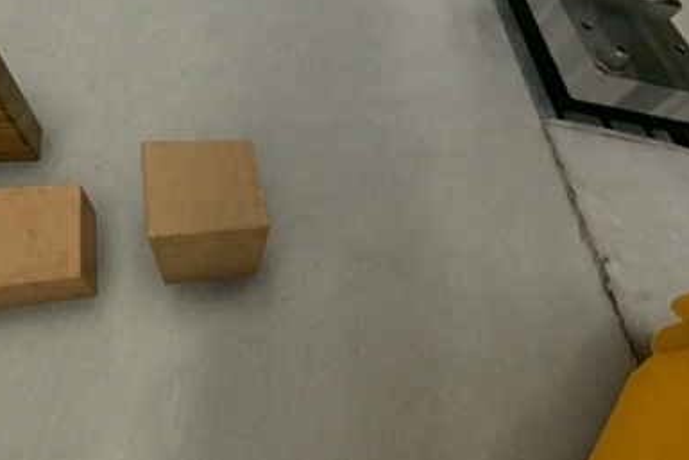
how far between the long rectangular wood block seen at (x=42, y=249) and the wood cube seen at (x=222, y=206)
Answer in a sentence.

I'd say 1.9 in.

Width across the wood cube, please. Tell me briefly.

Best guess: 1.2 in.

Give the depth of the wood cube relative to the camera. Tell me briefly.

Looks like 3.5 in.

